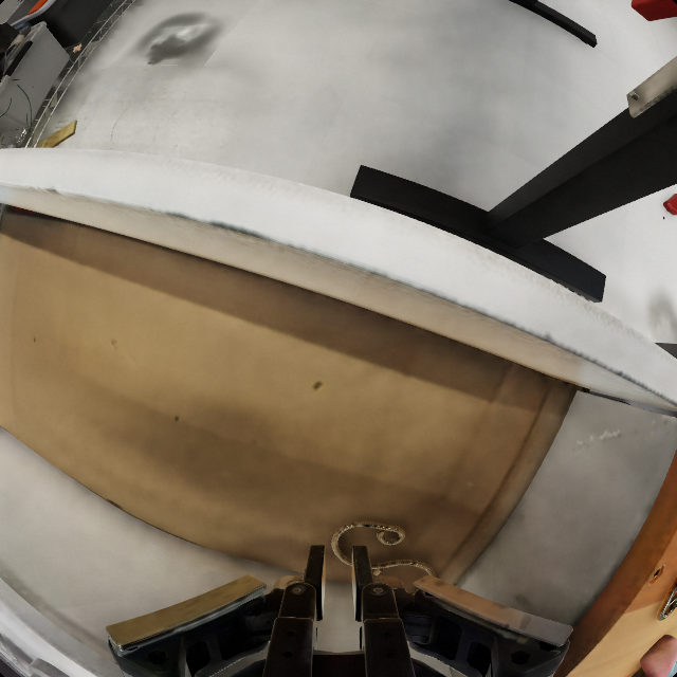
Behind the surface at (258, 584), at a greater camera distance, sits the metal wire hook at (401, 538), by 4.8 centimeters.
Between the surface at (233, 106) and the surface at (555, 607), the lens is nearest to the surface at (555, 607).
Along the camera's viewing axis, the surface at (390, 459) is 13.4 centimeters out.
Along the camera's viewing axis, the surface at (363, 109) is 60.0 centimeters out.
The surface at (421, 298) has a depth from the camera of 6.2 centimeters.
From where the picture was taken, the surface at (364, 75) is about 59.6 centimeters away.
